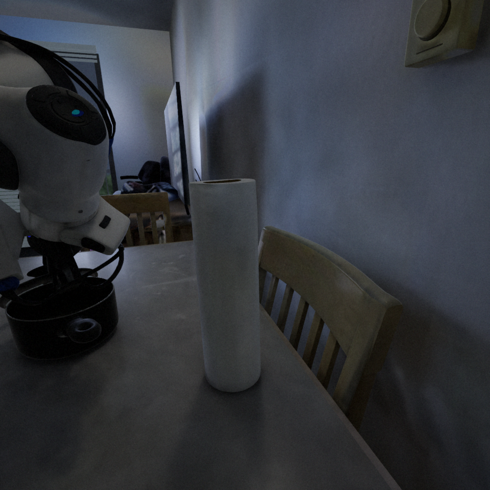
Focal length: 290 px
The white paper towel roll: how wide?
79 millimetres

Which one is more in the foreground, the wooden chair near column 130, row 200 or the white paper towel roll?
The white paper towel roll

